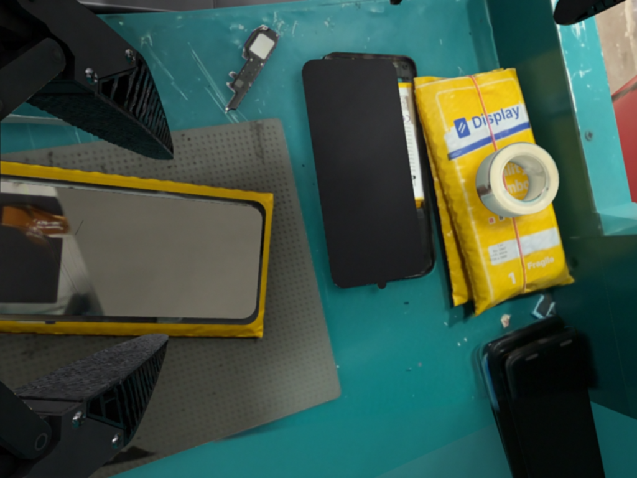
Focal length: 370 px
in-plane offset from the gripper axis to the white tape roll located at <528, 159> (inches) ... right 8.5, up 2.4
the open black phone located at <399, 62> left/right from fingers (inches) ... right 5.1
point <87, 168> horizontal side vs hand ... left
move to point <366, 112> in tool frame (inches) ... right 4.1, up 3.7, forward 2.8
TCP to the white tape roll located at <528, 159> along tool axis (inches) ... 2.7
